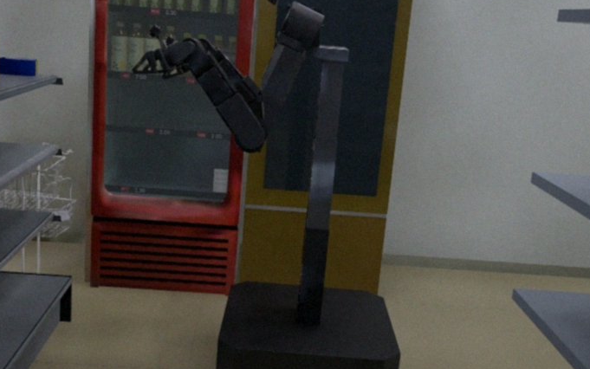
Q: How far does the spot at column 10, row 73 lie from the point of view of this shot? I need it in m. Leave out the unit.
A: 2.60
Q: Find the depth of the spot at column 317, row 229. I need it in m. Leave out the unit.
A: 2.47
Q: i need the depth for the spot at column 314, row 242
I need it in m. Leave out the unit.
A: 2.48
